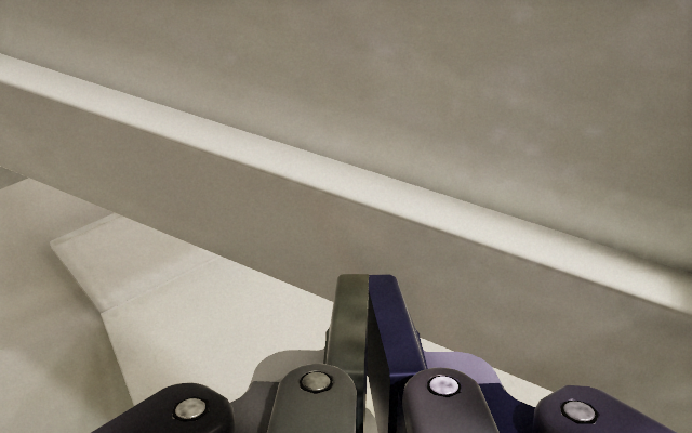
(1) How far away from the viewer does point 403,378 sit (centimeters)? Return JSON.
Solution: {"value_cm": 10.0}
(2) Depth-wise, point 76,366 or point 398,243: which comes first? Return JSON.
Solution: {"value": "point 398,243"}
(3) Nearer to camera: point 606,171, or point 367,427? Return JSON.
Solution: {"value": "point 606,171"}
(4) Point 231,324 or point 134,108: which one is farther away from the camera? Return JSON.
Solution: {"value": "point 231,324"}
